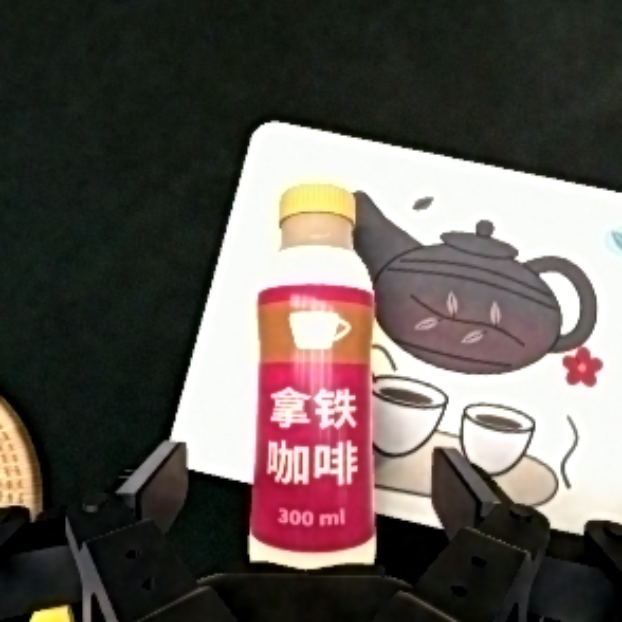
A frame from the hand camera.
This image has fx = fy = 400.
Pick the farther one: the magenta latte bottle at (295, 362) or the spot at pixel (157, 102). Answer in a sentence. The spot at pixel (157, 102) lies farther out.
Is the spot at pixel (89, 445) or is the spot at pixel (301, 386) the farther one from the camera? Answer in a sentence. The spot at pixel (89, 445) is more distant.
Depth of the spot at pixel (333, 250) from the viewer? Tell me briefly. Estimated at 7.2 inches.
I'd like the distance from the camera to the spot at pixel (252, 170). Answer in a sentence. It's 9.6 inches away.
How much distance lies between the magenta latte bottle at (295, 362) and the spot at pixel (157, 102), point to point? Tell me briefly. ~7.8 inches
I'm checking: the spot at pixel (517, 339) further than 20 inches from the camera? No
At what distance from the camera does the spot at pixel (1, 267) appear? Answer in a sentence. The depth is 9.4 inches.
